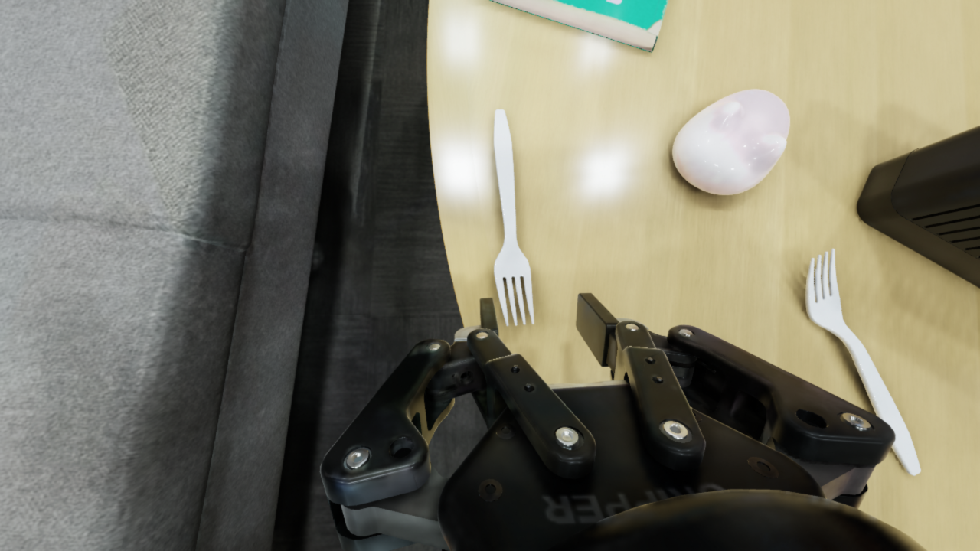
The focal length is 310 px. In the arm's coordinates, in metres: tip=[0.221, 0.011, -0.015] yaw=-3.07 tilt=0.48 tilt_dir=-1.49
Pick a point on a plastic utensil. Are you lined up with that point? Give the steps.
Plastic utensil: pixel (514, 257)
Where the gripper would land: (522, 311)
Error right in the image ~ -0.003 m
Error up in the image ~ 0.037 m
Image right, in the arm's axes = (cos(yaw), sin(yaw)) = (cos(-3.07), sin(-3.07)) = (-0.997, -0.072)
Image up, in the arm's axes = (-sin(yaw), cos(yaw)) = (0.072, -0.997)
Move = error right * image right + error up * image up = -0.003 * (-0.997, -0.072) + 0.037 * (0.072, -0.997) = (0.006, -0.037) m
Goal = tip + move = (0.221, 0.011) + (0.006, -0.037) = (0.227, -0.026) m
Length of the move = sqrt(0.006**2 + (-0.037)**2) = 0.037 m
Lined up (within 0.02 m)? 0.037 >= 0.02, so no
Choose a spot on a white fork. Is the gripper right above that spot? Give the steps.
White fork: pixel (818, 306)
Where the gripper would land: (522, 311)
Error right in the image ~ 0.211 m
Error up in the image ~ -0.008 m
Image right, in the arm's axes = (cos(yaw), sin(yaw)) = (cos(-3.07), sin(-3.07)) = (-0.997, -0.072)
Image up, in the arm's axes = (-sin(yaw), cos(yaw)) = (0.072, -0.997)
Move = error right * image right + error up * image up = 0.211 * (-0.997, -0.072) + (-0.008) * (0.072, -0.997) = (-0.211, -0.007) m
Goal = tip + move = (0.221, 0.011) + (-0.211, -0.007) = (0.010, 0.004) m
Length of the move = sqrt((-0.211)**2 + (-0.007)**2) = 0.211 m
Lined up (within 0.02 m)? 0.211 >= 0.02, so no
